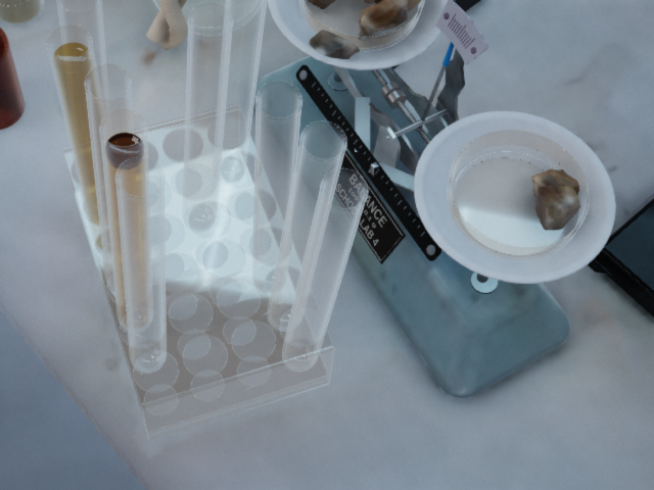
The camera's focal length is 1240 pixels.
Between the empty test tube seen at 139,291 and the spot at 76,365, the one more in the foreground is the empty test tube seen at 139,291.
Between the spot at 72,280 and the spot at 598,238, the object deeper in the scene is the spot at 72,280.
Looking through the camera, the white dish seen at 504,184 is about 52 centimeters away.
Looking at the spot at 481,22 and the spot at 586,408, the camera sits closer to the spot at 586,408.
Measured from the camera, the spot at 639,326 is 60 centimeters away.
Relative to the camera, the spot at 457,303 sits at a depth of 56 centimeters.
